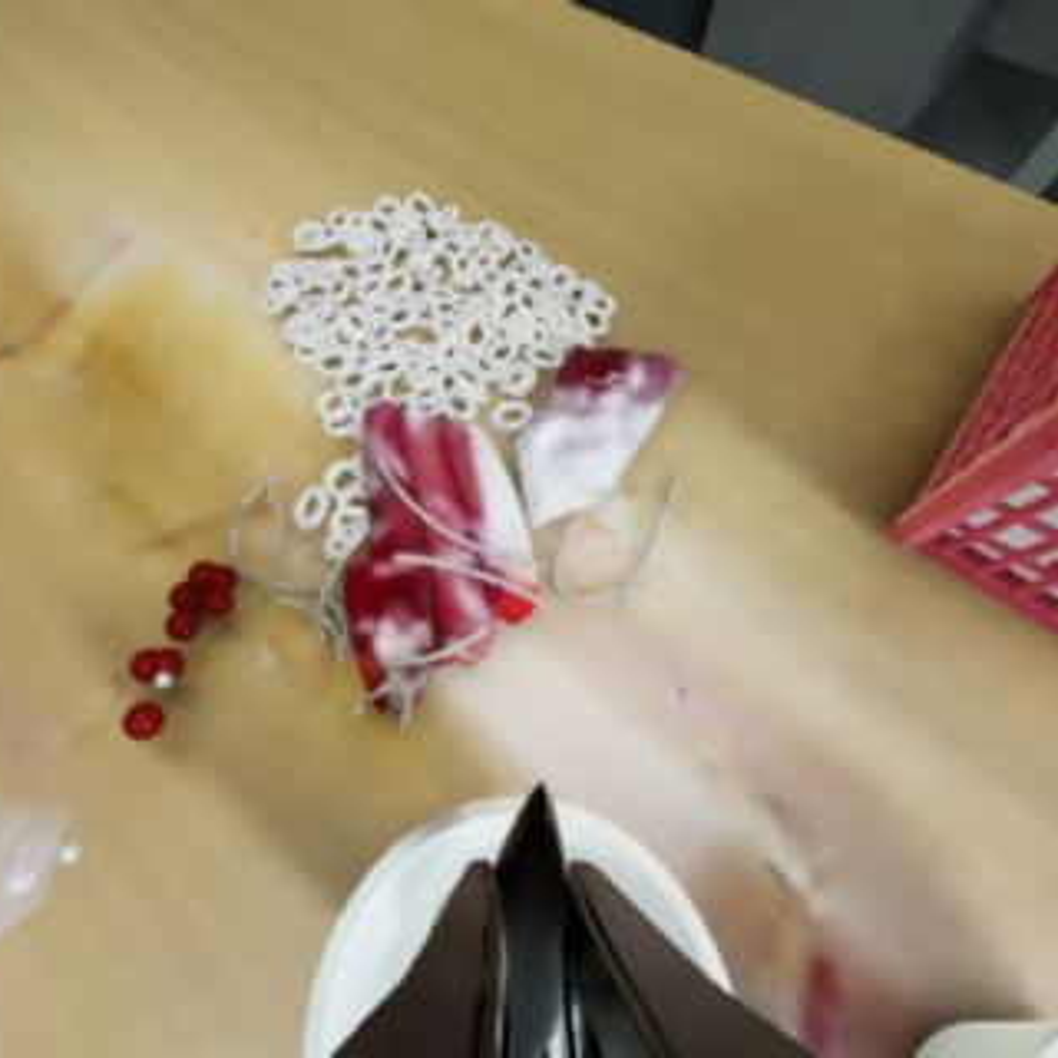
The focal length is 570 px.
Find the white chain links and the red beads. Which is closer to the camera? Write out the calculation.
White chain links: pixel (550, 312), depth ≈ 26.9 cm
Red beads: pixel (186, 603), depth ≈ 18.6 cm
Compare the depths: 18.6 < 26.9
Answer: red beads
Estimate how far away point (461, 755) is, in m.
0.18
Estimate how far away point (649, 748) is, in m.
0.18
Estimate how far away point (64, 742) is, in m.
0.19
